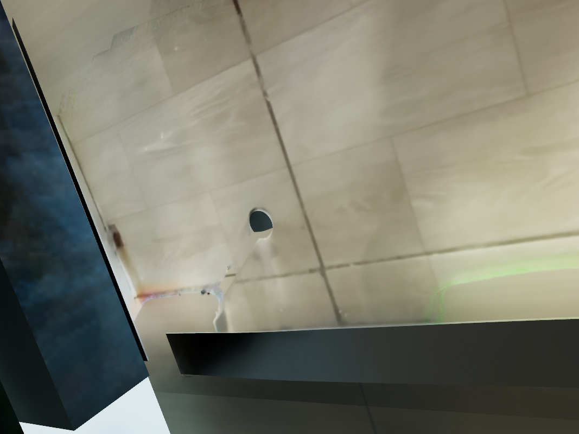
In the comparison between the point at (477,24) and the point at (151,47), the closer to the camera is the point at (477,24).
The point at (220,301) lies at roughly 70.7 cm from the camera.
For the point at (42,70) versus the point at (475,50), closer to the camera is the point at (475,50).
